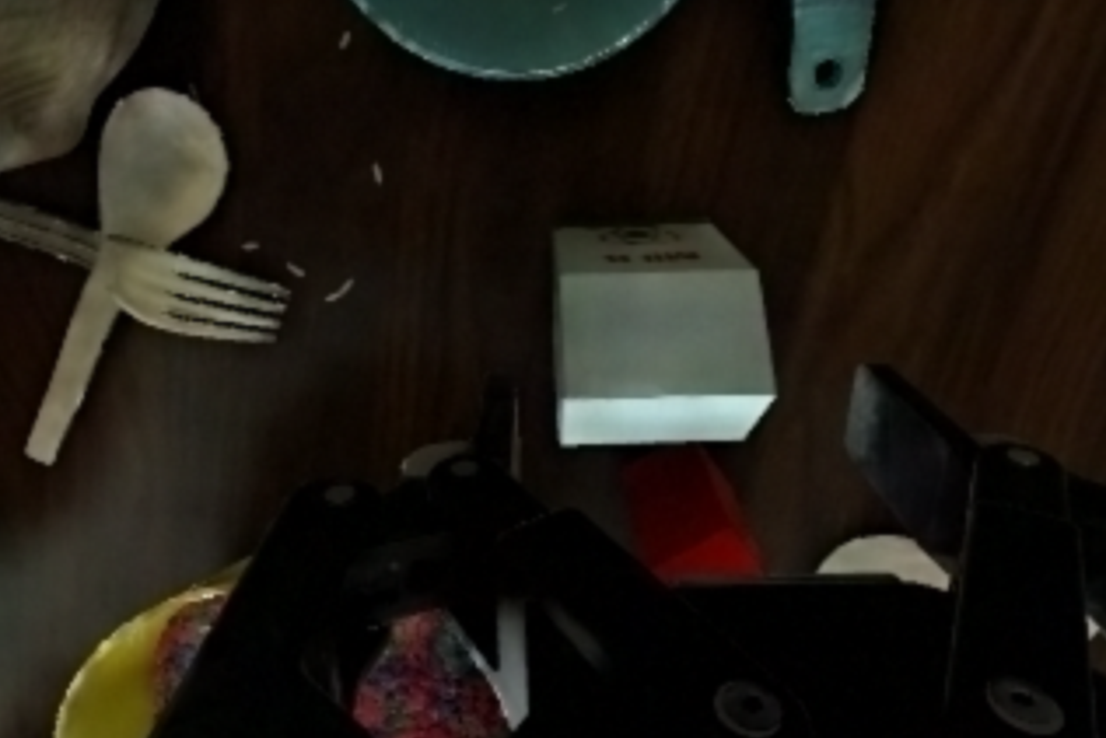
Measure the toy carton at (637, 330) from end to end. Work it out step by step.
Actual size ≈ 5.2 cm
Endpoints: (553, 333), (766, 326)
Size in the image = √((766 - 553)² + (333 - 326)²) = 213 px
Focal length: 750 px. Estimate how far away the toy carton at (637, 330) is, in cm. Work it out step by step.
Depth = focal length · actual size / size in the image = 750 · 5.2 / 213 = 18.3 cm
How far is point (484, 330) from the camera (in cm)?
25.5
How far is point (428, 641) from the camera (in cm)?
25.7
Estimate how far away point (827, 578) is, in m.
0.096
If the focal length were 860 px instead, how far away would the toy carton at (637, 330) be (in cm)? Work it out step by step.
Depth = focal length · actual size / size in the image = 860 · 5.2 / 213 = 21.0 cm
